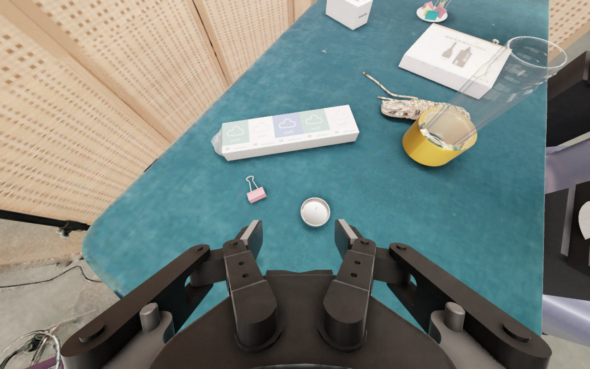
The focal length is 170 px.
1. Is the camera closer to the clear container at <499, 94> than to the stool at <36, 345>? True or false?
True
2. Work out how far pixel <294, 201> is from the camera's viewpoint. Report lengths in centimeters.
It's about 32.9 centimeters away.
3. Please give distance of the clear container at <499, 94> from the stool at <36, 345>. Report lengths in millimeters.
It comes to 1810 millimeters.
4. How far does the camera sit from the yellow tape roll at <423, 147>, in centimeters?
Roughly 32.5 centimeters.
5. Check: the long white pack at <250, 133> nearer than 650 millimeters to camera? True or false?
True
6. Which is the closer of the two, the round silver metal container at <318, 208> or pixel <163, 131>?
I'd say the round silver metal container at <318, 208>.
